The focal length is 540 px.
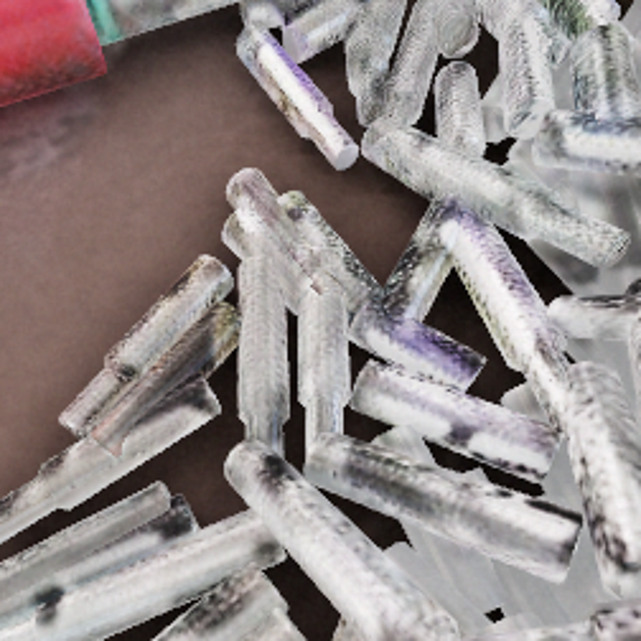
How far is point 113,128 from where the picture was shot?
0.442ft

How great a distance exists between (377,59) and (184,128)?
4.7 centimetres

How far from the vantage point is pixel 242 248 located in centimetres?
10.6

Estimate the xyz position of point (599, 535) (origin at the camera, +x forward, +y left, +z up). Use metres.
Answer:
(0.064, -0.031, -0.025)

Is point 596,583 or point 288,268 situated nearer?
point 596,583

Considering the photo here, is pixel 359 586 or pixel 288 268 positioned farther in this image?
pixel 288 268

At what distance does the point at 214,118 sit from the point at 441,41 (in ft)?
0.17

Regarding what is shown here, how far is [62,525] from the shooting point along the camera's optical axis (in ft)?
0.27

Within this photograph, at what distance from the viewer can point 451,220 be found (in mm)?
106

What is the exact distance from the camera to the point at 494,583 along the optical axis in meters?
0.07

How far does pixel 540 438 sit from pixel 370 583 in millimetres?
35

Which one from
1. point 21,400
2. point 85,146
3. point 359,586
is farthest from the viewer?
point 85,146

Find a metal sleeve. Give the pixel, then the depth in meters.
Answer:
(522,103), 0.114 meters

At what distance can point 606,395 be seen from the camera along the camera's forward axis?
77 mm

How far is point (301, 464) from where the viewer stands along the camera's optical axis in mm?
90

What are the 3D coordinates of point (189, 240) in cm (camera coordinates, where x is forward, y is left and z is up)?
(11.6, 3.0, 1.6)

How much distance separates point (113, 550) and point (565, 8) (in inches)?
5.43

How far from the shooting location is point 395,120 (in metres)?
0.12
